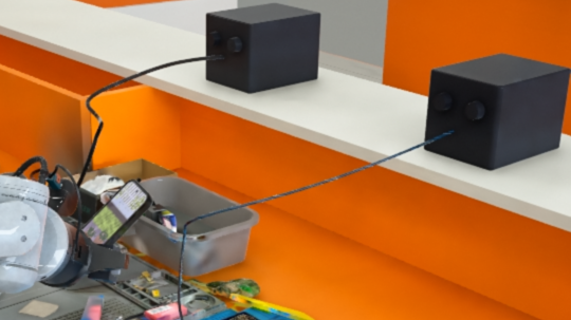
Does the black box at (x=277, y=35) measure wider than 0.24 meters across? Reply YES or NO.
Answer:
NO
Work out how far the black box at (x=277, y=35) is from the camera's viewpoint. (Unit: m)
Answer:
1.58 meters
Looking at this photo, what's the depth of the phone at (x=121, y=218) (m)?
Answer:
1.35 meters
